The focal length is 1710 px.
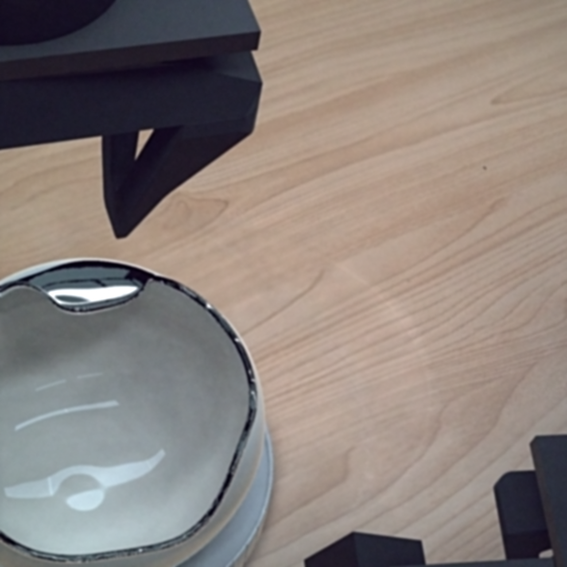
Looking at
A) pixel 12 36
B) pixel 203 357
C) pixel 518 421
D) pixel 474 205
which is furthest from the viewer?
pixel 474 205

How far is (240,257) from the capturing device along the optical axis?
0.840 metres

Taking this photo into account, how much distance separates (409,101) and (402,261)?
0.389 ft

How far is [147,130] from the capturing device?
2.919 ft

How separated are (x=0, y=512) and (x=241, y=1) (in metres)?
0.375

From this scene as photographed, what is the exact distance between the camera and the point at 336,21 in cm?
96.6

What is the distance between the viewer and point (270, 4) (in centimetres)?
96.9

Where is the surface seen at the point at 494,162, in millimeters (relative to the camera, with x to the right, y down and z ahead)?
(112, -64, 908)

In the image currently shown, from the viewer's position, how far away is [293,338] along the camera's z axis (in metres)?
0.811

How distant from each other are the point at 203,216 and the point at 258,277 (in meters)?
0.047

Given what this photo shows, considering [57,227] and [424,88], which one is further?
[424,88]

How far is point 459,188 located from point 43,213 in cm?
21.6

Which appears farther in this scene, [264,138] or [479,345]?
[264,138]

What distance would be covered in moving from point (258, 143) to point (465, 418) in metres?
0.196

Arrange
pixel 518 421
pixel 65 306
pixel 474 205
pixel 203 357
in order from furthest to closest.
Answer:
pixel 474 205 > pixel 518 421 > pixel 203 357 > pixel 65 306

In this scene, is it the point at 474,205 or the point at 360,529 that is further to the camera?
the point at 474,205

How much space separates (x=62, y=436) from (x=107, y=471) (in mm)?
25

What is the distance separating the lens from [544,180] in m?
0.903

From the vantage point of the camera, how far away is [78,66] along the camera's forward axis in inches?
14.33

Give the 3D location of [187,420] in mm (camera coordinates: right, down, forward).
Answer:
(-41, 58, 730)

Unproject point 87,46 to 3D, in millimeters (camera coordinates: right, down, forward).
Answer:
(-42, -50, 362)

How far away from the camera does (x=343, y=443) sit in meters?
0.775

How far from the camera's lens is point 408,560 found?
459 mm
